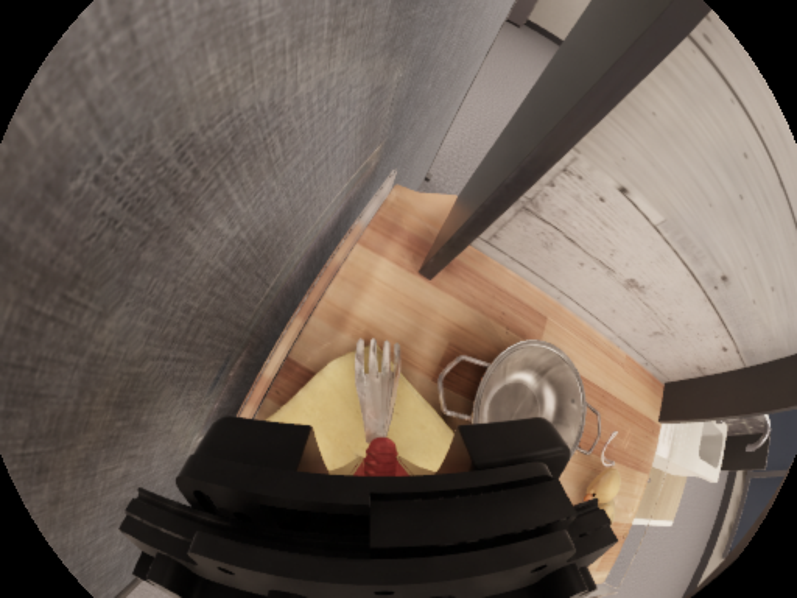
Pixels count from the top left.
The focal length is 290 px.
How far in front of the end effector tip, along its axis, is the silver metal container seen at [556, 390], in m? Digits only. 0.050
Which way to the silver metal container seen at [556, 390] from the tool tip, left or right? right
